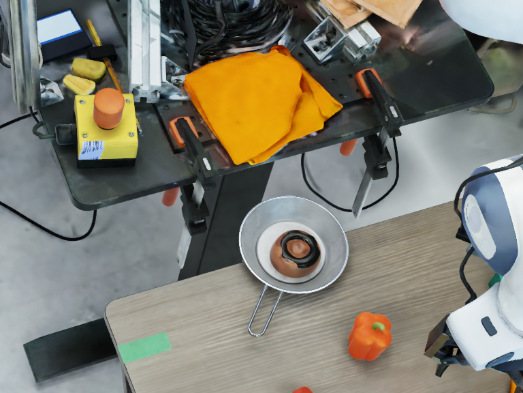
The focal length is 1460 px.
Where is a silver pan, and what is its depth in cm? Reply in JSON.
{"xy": [257, 238], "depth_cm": 180.8}
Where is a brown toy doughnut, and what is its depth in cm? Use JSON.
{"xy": [295, 260], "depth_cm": 176.6}
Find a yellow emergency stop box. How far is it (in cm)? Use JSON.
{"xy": [99, 138], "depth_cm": 177.5}
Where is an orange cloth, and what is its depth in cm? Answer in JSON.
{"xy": [255, 129], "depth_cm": 185.9}
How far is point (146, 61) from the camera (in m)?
1.862
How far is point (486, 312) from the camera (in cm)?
149.7
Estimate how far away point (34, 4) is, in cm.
166.8
